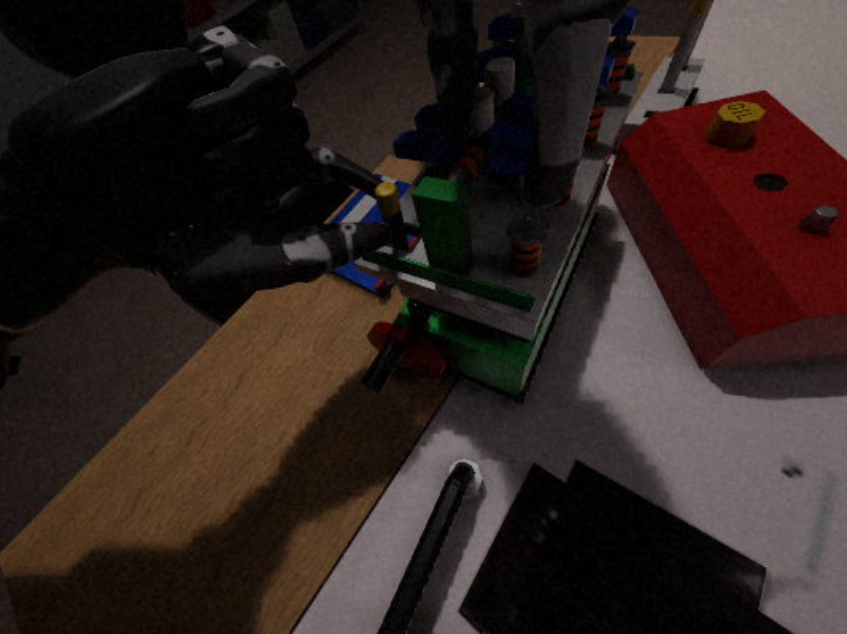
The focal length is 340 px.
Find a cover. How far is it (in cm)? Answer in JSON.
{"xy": [700, 180], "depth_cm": 25.2}
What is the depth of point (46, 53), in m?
0.356
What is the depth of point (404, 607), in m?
0.182
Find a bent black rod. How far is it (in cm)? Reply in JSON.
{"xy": [421, 566], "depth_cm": 18.9}
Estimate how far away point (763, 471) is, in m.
0.213
